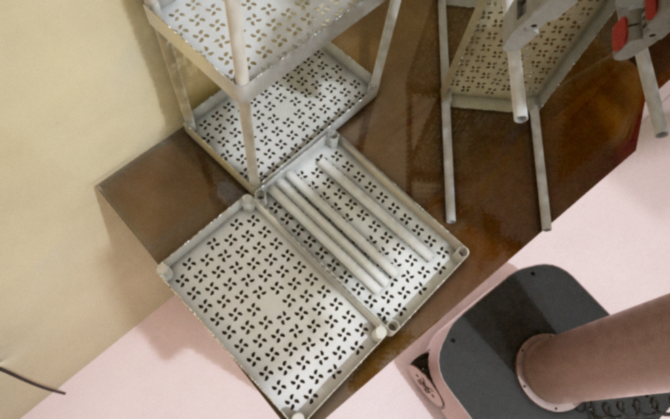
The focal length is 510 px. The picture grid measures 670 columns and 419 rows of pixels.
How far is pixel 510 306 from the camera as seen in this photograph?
1365mm

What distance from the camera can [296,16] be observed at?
699mm

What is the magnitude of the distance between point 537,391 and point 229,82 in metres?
1.07

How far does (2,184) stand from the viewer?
0.73m

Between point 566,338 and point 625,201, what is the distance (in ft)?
3.02

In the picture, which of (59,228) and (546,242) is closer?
(59,228)

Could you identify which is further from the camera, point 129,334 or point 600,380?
point 129,334

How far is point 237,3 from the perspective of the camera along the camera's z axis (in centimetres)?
49.4

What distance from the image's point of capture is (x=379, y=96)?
99.1 cm

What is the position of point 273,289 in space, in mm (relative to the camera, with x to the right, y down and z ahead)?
(-99, 130, 820)

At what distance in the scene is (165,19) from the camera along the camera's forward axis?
68.0cm

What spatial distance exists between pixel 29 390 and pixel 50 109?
36.56 inches

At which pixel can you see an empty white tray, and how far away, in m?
[349, 362], 0.779 m

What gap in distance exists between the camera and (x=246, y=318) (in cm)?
79.4

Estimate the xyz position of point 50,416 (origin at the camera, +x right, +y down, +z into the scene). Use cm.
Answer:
(-77.6, 56.5, 138.5)

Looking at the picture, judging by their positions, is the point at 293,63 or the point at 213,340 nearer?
the point at 293,63

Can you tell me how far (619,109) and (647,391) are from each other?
1.784ft

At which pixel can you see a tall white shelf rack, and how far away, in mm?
(286,59), 635 mm

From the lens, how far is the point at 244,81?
0.60 metres
